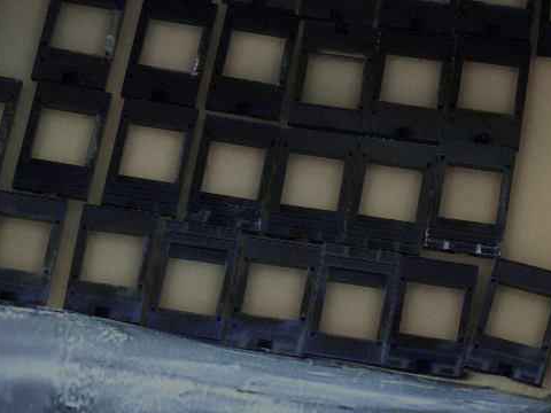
Looking through the camera, point (450, 28) is about 1.84m away.
Along the camera's viewing axis, point (280, 53) is 1.84m out.
The range from the camera to point (400, 321) is 1.75m.
The distance from point (52, 196) to point (280, 53) is 0.19m.
